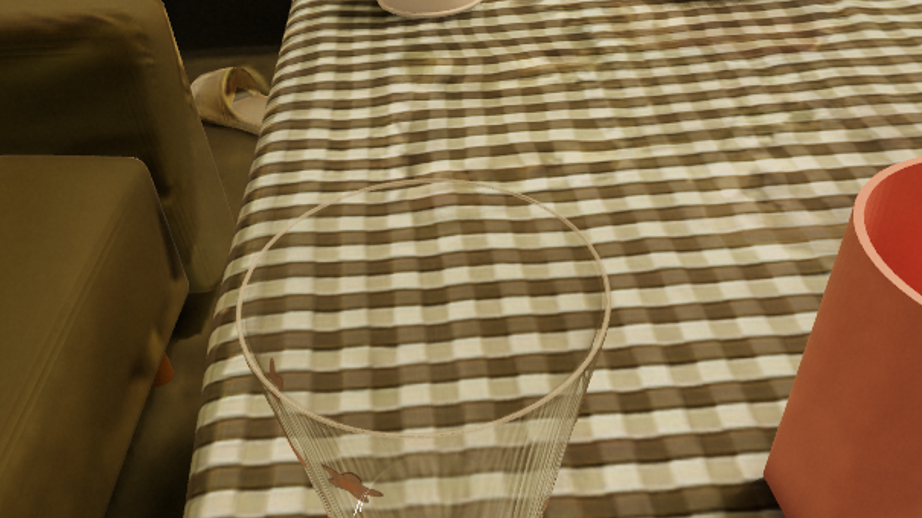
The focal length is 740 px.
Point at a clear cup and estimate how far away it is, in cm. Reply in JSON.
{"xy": [451, 291], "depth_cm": 19.5}
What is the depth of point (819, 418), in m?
0.180
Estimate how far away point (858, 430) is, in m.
0.164
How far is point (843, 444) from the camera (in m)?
0.171
